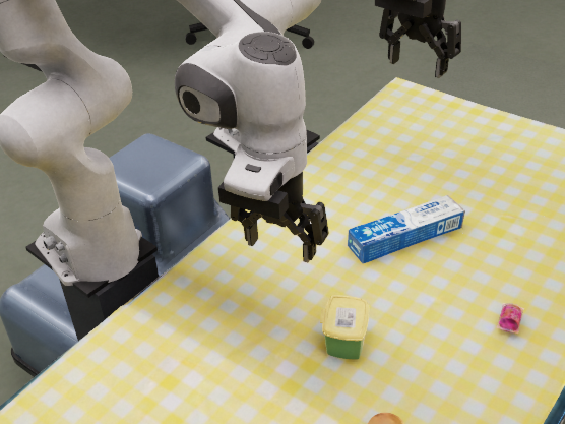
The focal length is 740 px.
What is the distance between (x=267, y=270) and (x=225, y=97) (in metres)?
0.53

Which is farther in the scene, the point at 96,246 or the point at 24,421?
the point at 96,246

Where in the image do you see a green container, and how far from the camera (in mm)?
[344,343], 1183 mm

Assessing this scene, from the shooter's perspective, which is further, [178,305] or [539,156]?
[539,156]

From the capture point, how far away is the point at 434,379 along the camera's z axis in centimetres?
118.1

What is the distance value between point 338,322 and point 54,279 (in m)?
0.97

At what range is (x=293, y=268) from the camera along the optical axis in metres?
1.38

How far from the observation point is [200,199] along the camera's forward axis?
5.408ft

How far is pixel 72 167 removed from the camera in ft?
3.92

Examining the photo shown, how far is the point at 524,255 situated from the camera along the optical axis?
1.40m

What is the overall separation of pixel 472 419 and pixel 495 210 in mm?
510

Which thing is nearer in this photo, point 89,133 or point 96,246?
point 89,133

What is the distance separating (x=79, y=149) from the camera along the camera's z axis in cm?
119.0

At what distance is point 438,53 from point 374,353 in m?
0.52

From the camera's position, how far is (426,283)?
4.425 feet

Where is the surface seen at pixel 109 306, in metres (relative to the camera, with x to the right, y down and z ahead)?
(-0.329, 0.179, 1.378)

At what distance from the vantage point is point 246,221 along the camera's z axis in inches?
42.88

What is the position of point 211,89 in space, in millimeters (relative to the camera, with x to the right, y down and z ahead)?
(-89, -152, 923)
